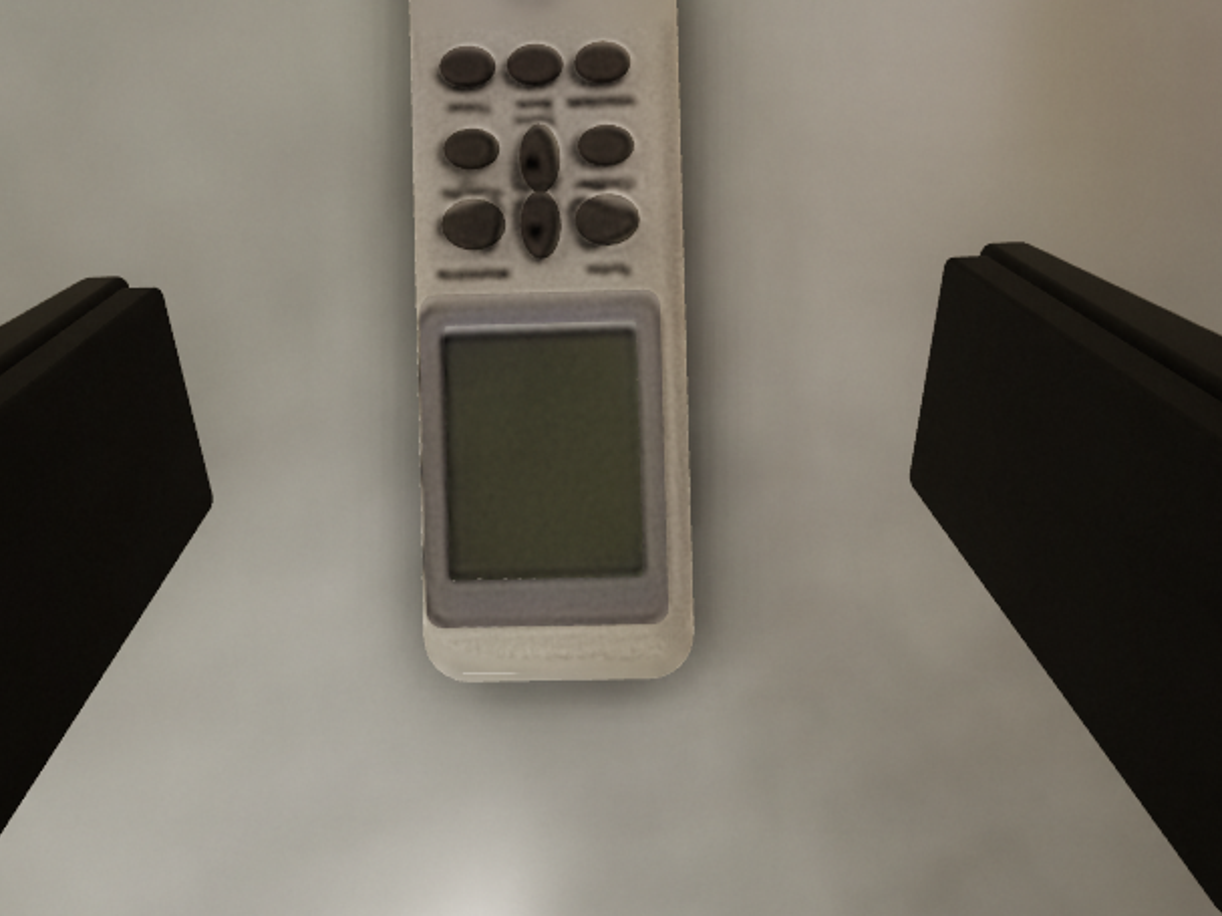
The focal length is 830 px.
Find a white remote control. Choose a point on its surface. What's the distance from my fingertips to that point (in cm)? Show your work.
Where the fingertips would meet: at (553, 388), depth ≈ 7.5 cm
White remote control: at (580, 470), depth ≈ 12.5 cm
Forward = object depth − fingertip depth = 12.5 − 7.5 = 5.0 cm
Right of the fingertips ≈ 0.5 cm
Down from the fingertips ≈ 1.4 cm
Straight-line distance = √(forward² + right² + down²) = √(5.0² + 0.5² + 1.4²) = 5.2 cm
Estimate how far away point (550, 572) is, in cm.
12.5
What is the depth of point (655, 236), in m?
0.126
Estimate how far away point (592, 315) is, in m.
0.125
